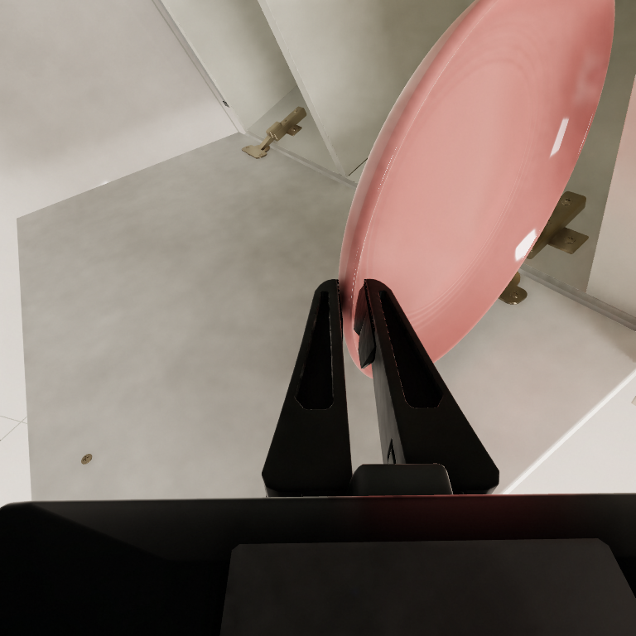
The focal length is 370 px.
[request] Tell me if point <517, 440> is beyond 0.3 m from the camera. (yes/no)
[reply] No.
[request] Estimate the camera's range to point <495, 33>. Round it.
[reply] The estimated depth of point <495, 33> from the camera is 0.13 m.
[request] Camera distance of point <147, 214>? Round it.
[reply] Judging by eye, point <147, 214> is 0.50 m from the camera.
[request] Is point <145, 207> at a shallower depth than point <500, 289>? (yes/no)
[reply] No.
